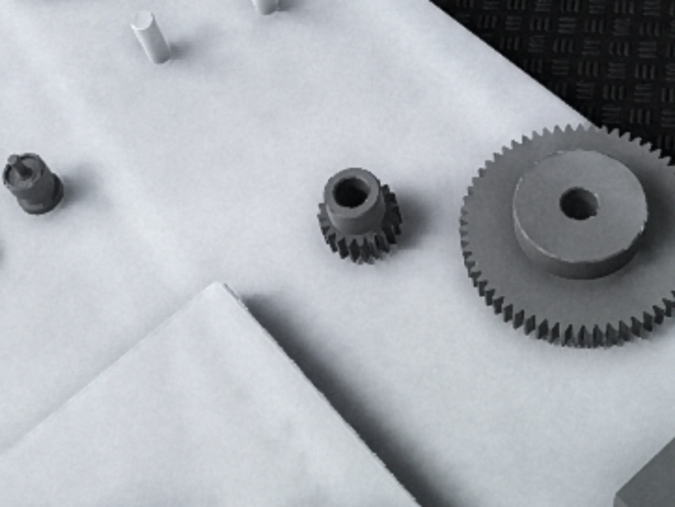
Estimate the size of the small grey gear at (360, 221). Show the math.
Physical size ≈ 2.5 cm
Endpoints: (346, 169), (369, 253)
Size in pixels = √((369 − 346)² + (253 − 169)²) = 87 px
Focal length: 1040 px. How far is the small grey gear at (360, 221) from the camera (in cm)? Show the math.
Distance from the camera = focal length × physical size ÷ size in pixels = 1040 × 2.5 ÷ 87 = 29.9 cm
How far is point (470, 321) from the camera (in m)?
0.278
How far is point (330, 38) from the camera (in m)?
0.339
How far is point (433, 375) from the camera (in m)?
0.272
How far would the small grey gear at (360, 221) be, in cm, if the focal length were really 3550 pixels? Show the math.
Distance from the camera = focal length × physical size ÷ size in pixels = 3550 × 2.5 ÷ 87 = 102.0 cm
